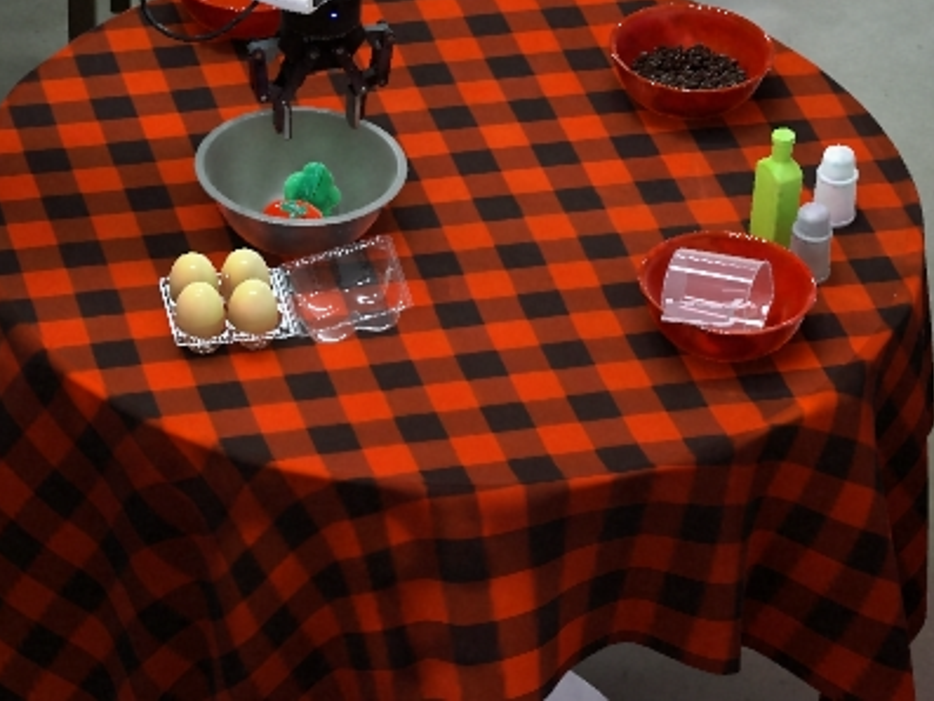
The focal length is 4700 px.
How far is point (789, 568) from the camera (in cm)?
432.2
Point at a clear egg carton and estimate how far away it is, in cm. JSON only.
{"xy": [347, 274], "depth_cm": 432.0}
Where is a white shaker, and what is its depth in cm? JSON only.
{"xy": [836, 182], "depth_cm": 443.0}
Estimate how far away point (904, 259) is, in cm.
441.4
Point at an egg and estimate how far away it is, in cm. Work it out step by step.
Location: (255, 318)
Edges: (252, 280), (252, 333)
Span in pixels = 333 - 280 = 53 px
Physical span ~ 4.8 cm
Distance from the camera = focal length * physical span / span in pixels = 4700 * 4.8 / 53 = 425.7 cm
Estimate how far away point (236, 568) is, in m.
4.199
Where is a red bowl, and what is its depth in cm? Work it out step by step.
Location: (699, 339)
Edges: (645, 296), (815, 296)
Span in pixels = 815 - 645 = 170 px
Physical span ~ 15.6 cm
Distance from the camera = focal length * physical span / span in pixels = 4700 * 15.6 / 170 = 431.3 cm
